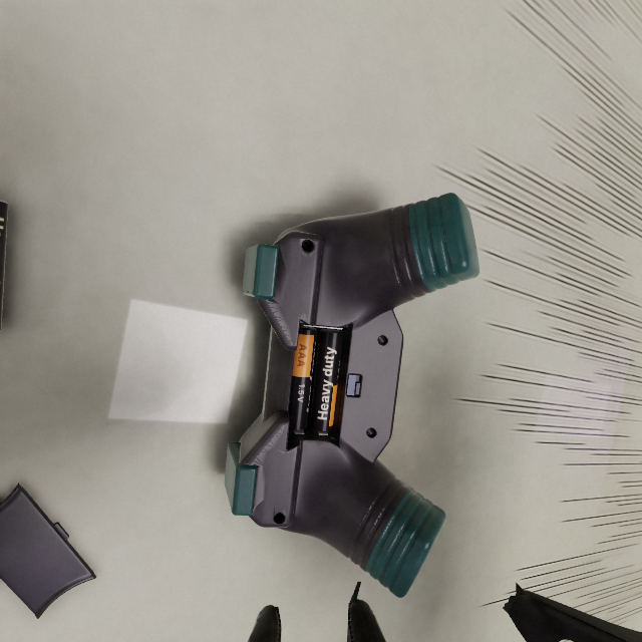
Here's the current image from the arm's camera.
What's the horizontal offset of the black battery at 302,374 from the tool tip in this view? Reply in plain English.

The lateral offset of the black battery at 302,374 from the gripper fingertips is 0.6 cm to the left.

Hey, is the u-shaped gadget at 311,490 within 5 cm of your fingertips right now? Yes or no?

No.

Work out how far left or right point 426,223 is from the claw. Reply in plain English.

The lateral offset of point 426,223 from the gripper fingertips is 4.0 cm to the right.

Report the depth value at the dark grey battery cover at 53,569. Reply in plain English.

Judging by eye, the dark grey battery cover is 14.8 cm from the camera.

Work out how the tool tip must move in its own frame to touch the battery at 323,363. Reply in plain English.

Reaching the battery at 323,363 means the fingers travel 0.3 cm to the right, 2.5 cm up and 8.8 cm forward.

